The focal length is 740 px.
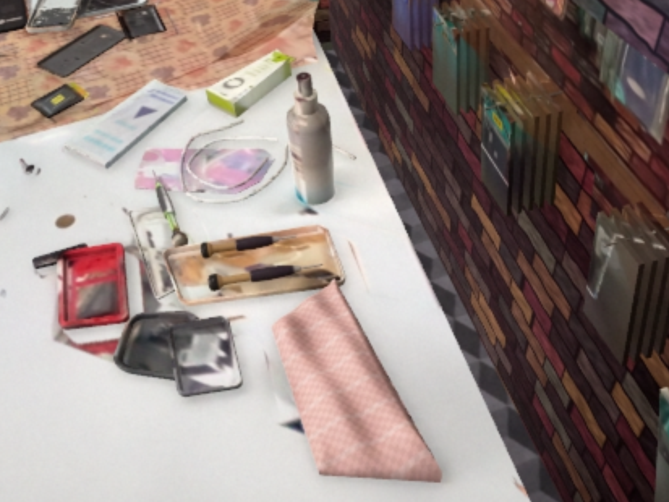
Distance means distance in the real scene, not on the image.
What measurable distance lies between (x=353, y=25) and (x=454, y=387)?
155.1cm

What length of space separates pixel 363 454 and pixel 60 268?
15.91 inches

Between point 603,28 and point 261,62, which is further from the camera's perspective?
point 261,62

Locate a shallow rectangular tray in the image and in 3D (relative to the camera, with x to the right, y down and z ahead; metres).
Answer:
(188, 282), at (-0.159, 0.034, 0.819)

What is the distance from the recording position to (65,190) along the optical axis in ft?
3.075

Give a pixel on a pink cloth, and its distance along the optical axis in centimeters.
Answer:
(353, 384), 69.5 centimeters

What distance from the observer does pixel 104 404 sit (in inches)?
28.83

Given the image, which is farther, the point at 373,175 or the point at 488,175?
the point at 488,175

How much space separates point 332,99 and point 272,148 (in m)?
0.127

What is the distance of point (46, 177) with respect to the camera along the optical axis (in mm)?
955

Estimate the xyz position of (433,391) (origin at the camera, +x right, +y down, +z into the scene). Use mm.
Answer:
(96, 135, 720)

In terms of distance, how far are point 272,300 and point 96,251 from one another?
0.213m

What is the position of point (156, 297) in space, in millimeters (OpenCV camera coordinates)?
(-191, 49, 810)

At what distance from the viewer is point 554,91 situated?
3.315 feet

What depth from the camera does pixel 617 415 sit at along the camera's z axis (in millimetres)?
1082

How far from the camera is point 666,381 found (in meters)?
0.928

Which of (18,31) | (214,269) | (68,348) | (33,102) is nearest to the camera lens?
(68,348)

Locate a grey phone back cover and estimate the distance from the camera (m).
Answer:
(65, 59), 1.130 m

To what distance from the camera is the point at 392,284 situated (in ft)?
2.656

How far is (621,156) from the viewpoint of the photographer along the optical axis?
897 millimetres
